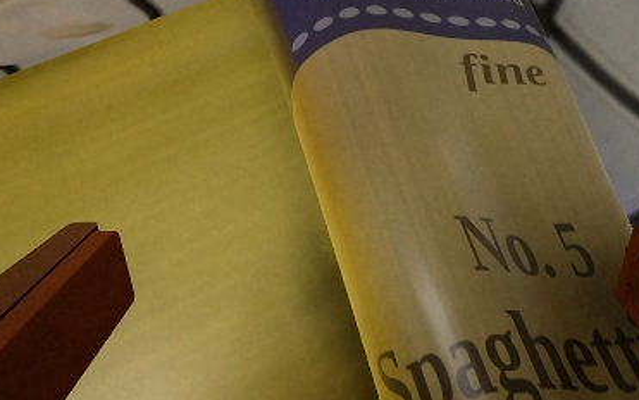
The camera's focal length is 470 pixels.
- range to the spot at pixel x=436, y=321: 7.9 cm
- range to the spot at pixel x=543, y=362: 7.3 cm
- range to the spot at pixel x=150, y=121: 15.5 cm
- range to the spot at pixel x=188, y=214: 14.2 cm
